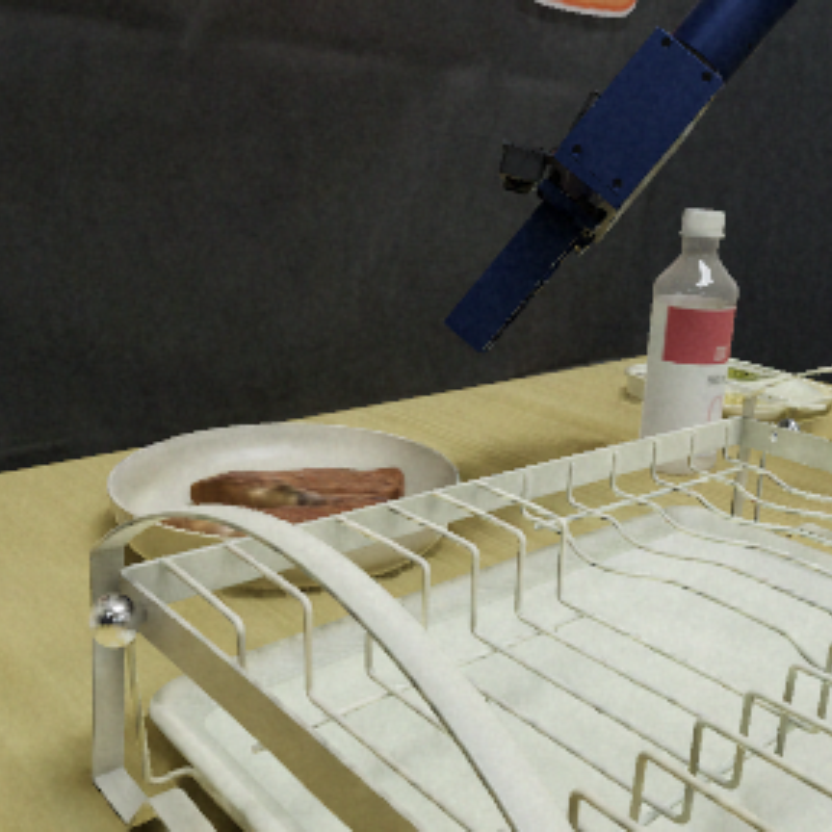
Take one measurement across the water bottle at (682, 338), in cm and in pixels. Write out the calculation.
Physical size: about 5.9 cm
Endpoints: (650, 335), (730, 343)
Size in pixels = sqrt((730 - 650)^2 + (343 - 335)^2) = 80 px
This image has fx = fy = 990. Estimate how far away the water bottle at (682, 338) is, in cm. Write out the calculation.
Depth = focal length * physical size / size in pixels = 990 * 5.9 / 80 = 73.0 cm
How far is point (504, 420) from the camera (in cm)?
87.5
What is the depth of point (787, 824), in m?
0.360
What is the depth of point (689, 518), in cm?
62.8
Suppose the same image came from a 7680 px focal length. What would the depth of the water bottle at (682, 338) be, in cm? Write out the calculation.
Depth = focal length * physical size / size in pixels = 7680 * 5.9 / 80 = 566.4 cm
